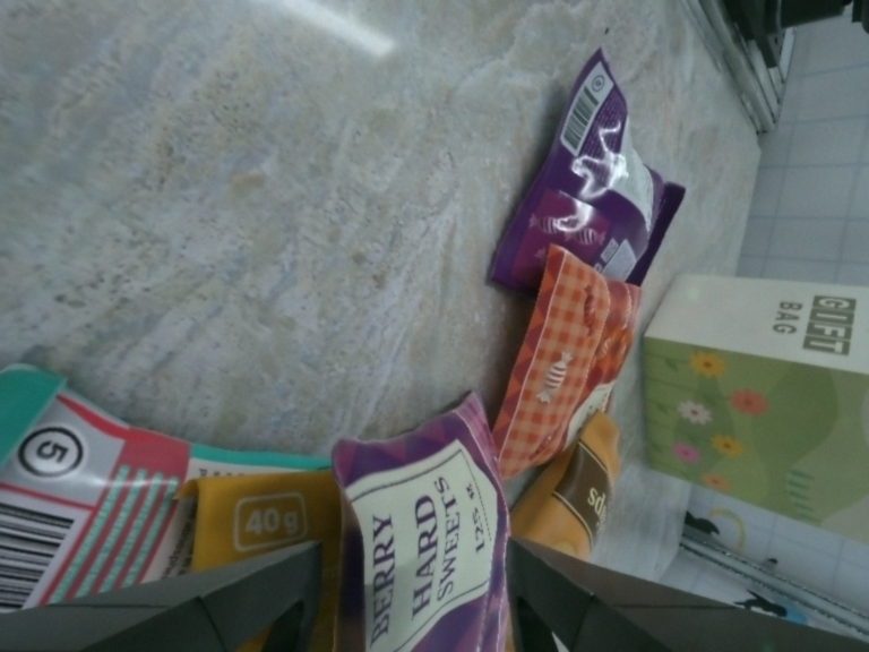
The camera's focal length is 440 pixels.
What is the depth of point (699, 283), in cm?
44.4
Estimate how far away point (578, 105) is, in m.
0.24
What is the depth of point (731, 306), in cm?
40.6
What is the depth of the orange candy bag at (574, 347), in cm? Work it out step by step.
Physical size ≈ 12.1 cm
Edge pixels: (538, 465), (597, 273)
Size in the image = √((597 - 538)² + (465 - 273)²) = 201 px
Depth = focal length × physical size / size in the image = 440 × 12.1 / 201 = 26.5 cm
